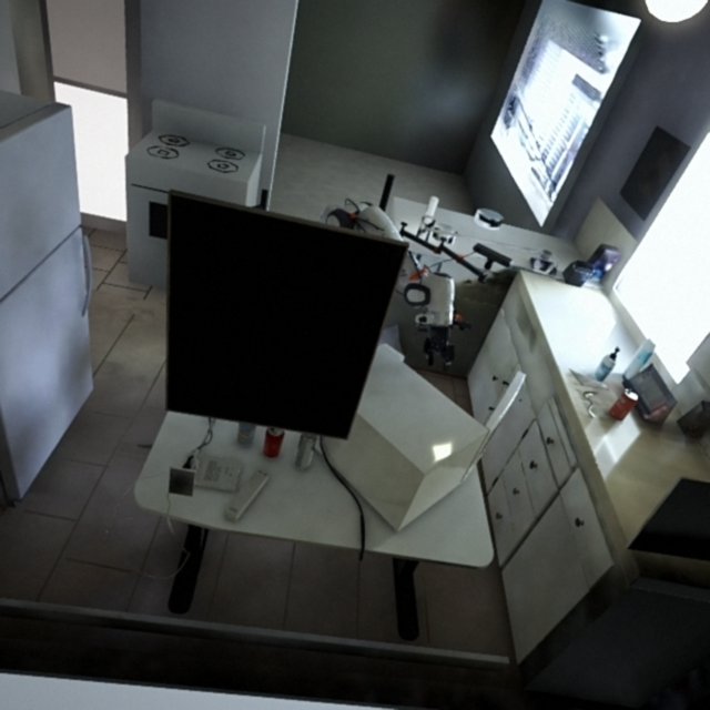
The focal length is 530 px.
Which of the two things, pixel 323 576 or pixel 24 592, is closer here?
pixel 24 592

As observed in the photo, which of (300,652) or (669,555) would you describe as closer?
(669,555)

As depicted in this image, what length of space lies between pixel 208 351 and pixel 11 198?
40.81 inches

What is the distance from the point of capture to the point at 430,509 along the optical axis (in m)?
1.88

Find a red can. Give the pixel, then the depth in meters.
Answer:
(631, 398), 2.136 meters

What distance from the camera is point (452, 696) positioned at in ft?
6.98

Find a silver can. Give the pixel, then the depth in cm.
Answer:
(305, 440), 179.9 cm

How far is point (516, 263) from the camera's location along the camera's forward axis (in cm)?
320.8

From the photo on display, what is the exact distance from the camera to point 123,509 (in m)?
2.43

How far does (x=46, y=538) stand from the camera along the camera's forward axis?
2243mm

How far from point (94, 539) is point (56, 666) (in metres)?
0.50

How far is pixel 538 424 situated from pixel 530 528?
47.3cm

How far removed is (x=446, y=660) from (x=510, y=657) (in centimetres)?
33.3

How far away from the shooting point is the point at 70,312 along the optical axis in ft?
7.65

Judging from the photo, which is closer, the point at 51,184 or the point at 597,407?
the point at 51,184

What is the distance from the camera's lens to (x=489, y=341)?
11.144 feet

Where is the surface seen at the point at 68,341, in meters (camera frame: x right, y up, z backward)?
(-1.279, 0.062, -2.374)

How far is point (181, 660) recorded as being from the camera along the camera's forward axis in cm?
200.4

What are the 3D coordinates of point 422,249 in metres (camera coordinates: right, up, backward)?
(0.394, 0.622, -3.127)
